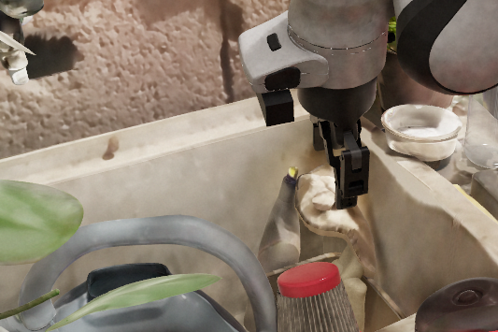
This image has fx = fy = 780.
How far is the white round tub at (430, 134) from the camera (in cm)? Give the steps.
Physical size ≈ 7.8 cm
Edge pixels: (381, 118), (455, 142)
Apparent size = √((455 − 381)² + (142 − 118)²) = 78 px
Depth = focal length × physical size / apparent size = 780 × 7.8 / 78 = 78.0 cm
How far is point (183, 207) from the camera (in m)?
0.85
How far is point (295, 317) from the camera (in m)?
0.55
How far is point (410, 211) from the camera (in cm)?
76.2
